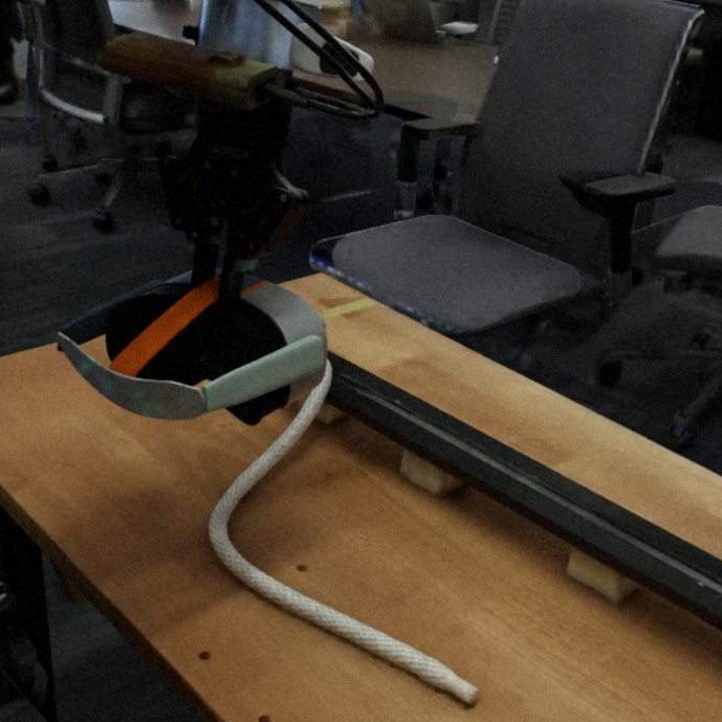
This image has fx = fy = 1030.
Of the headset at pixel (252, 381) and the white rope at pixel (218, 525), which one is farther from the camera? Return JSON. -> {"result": "white rope"}
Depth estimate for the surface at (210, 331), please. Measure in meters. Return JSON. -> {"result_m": 0.850}
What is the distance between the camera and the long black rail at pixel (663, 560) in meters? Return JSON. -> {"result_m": 0.858}
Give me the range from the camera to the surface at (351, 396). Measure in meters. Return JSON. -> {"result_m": 1.064}
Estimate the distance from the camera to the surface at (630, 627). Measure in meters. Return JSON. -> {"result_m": 0.854}
